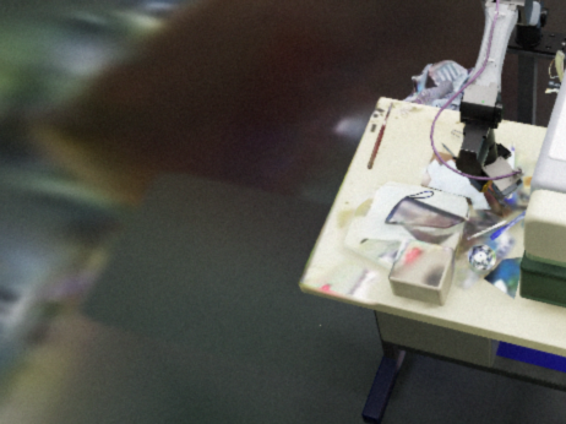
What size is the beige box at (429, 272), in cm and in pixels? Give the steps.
Actual size ≈ 13.1 cm
Edges: (392, 264), (453, 278)
Size in pixels = √((453 − 392)² + (278 − 264)²) = 63 px
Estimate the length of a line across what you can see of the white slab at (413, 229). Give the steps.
Actual size ≈ 24.7 cm
Edges: (354, 214), (460, 241)
Size in pixels = √((460 − 354)² + (241 − 214)²) = 109 px
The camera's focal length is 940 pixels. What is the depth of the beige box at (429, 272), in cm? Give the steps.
Depth = focal length × actual size / size in pixels = 940 × 13.1 / 63 = 195.5 cm
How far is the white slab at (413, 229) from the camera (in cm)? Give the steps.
Depth = focal length × actual size / size in pixels = 940 × 24.7 / 109 = 213.0 cm
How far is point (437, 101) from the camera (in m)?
2.590
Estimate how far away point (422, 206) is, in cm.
207.1
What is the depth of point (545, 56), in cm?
232.9
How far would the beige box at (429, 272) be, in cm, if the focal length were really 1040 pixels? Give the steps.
Depth = focal length × actual size / size in pixels = 1040 × 13.1 / 63 = 216.3 cm
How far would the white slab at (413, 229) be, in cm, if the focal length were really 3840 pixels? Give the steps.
Depth = focal length × actual size / size in pixels = 3840 × 24.7 / 109 = 870.2 cm
